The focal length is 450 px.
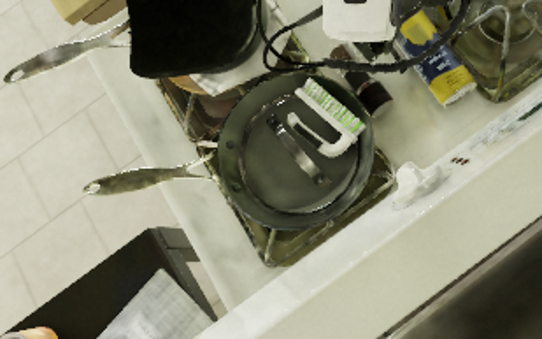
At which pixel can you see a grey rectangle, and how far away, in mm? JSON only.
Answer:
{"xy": [165, 336], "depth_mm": 850}

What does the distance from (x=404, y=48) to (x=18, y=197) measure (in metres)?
1.744

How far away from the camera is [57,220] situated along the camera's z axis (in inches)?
73.09

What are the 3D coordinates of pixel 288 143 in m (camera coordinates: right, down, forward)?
(0.027, -0.035, 0.569)

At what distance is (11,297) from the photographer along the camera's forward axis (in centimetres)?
185.4

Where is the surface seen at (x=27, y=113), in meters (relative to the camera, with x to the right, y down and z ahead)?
(-0.927, -0.235, 1.984)

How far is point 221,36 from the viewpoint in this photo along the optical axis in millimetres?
576

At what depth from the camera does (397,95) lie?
2.068ft

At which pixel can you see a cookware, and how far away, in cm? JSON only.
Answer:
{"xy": [276, 174], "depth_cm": 60.2}

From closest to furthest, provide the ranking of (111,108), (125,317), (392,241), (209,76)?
(392,241)
(209,76)
(125,317)
(111,108)

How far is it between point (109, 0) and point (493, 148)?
99.0 centimetres

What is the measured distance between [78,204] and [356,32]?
1.669 metres

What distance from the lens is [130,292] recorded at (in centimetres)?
89.2

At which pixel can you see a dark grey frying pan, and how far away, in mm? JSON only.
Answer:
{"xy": [227, 162], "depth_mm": 620}

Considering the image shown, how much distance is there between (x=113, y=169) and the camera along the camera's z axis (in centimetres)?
182.6

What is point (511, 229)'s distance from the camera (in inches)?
12.88

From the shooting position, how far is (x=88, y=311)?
2.987 feet

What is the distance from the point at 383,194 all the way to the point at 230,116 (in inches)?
9.18

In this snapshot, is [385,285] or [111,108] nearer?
[385,285]

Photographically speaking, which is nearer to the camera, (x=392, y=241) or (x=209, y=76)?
(x=392, y=241)
